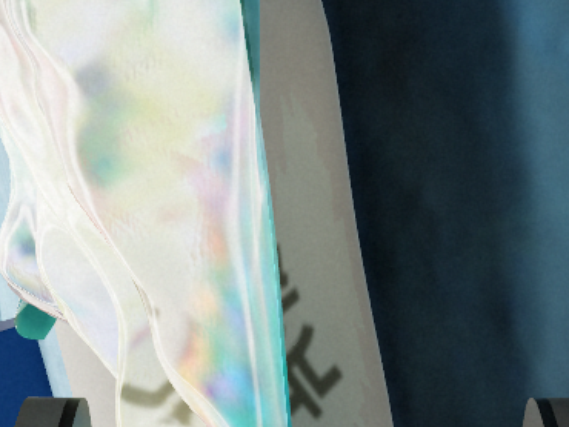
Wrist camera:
### what is distance of the spot at (357, 79) to the camera
~6.5 inches

### From the camera, how far is the spot at (308, 206)?
~6.4 inches

### So how far away from us is the spot at (286, 214) in this picture?
~6.2 inches

### Figure out whether the spot at (222, 137) or the spot at (6, 48) is nearer the camera.
the spot at (222, 137)

### how far between the spot at (308, 206) and the spot at (286, 214)
~0.2 inches

### Checking: how far is the spot at (383, 115) from my camera right now?
~6.3 inches

### Estimate the distance that separates the spot at (222, 137) and the spot at (336, 383).
~2.0 inches

